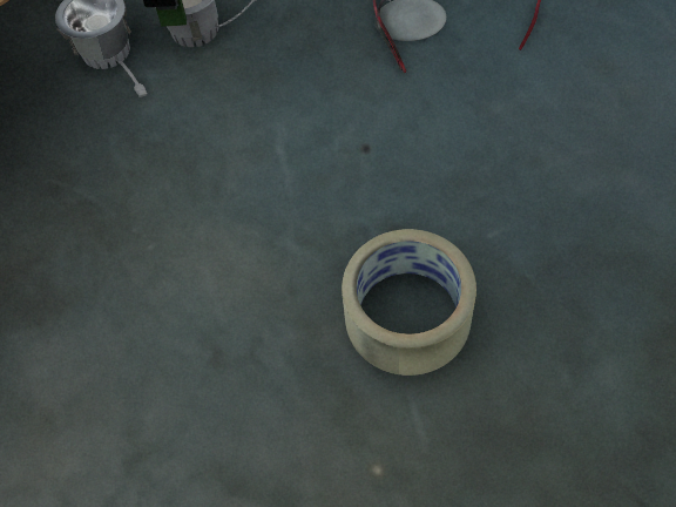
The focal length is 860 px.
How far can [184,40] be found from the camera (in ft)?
2.728

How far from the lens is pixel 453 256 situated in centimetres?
64.1

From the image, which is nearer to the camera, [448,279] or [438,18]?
[448,279]

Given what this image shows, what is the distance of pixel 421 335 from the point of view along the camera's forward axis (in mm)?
610

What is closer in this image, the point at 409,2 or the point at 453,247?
the point at 453,247

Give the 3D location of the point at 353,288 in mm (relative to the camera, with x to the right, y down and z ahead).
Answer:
(12, 26, 633)

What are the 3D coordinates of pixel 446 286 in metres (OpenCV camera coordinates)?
(0.086, 0.027, 0.680)

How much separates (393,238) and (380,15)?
288 mm

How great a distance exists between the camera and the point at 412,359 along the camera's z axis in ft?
2.045

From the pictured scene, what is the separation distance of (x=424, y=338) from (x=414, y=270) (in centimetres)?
9.3

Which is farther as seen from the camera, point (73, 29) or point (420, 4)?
point (420, 4)

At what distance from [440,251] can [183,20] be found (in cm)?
32.7

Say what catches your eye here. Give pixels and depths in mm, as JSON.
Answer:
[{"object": "led fixture", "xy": [93, 28], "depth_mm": 807}, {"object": "beige masking tape roll", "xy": [397, 357], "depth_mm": 622}]

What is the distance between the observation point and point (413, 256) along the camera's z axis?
0.670m

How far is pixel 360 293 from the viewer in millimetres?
669

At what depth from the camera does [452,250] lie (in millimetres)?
643

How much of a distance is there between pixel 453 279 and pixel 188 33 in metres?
0.363

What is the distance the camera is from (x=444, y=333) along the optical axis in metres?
0.609
